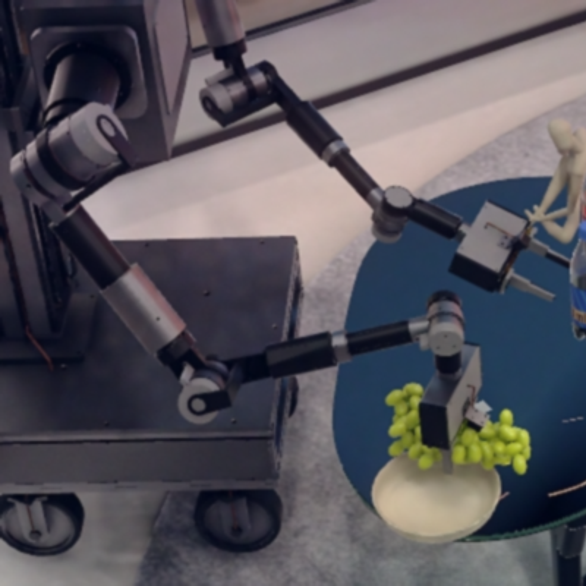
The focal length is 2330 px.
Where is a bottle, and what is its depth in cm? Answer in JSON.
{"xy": [583, 270], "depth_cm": 376.9}
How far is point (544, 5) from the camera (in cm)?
526.0
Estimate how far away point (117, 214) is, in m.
4.871
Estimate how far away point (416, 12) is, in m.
5.103
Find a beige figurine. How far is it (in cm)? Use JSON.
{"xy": [577, 148], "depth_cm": 400.5}
